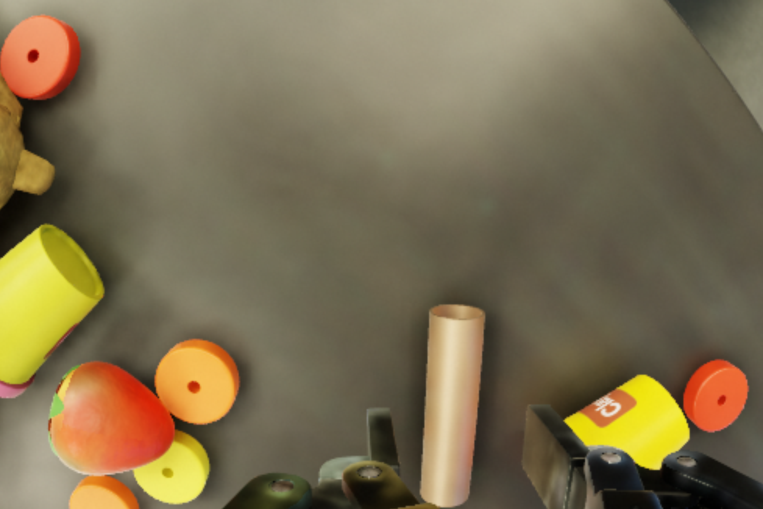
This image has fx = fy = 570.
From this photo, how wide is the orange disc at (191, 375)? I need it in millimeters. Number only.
33
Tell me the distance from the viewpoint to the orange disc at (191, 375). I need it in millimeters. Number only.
218
